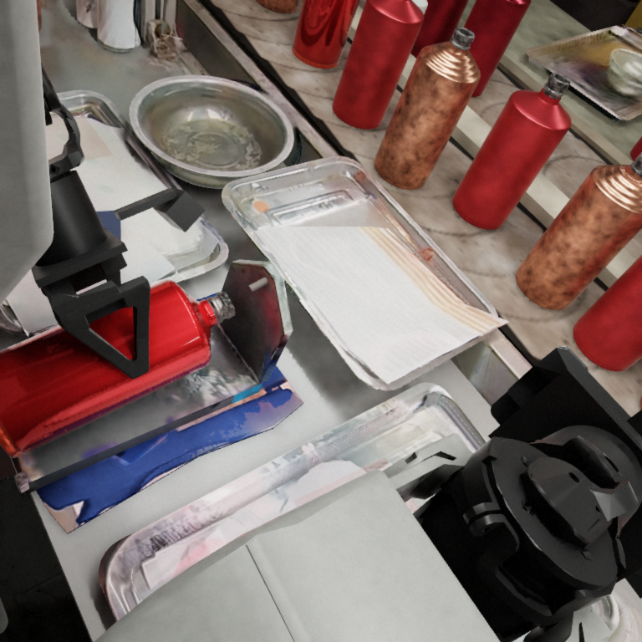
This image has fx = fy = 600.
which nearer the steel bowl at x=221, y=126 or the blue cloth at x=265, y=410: blue cloth
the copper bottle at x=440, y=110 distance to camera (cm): 72
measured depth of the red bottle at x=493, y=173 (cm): 74
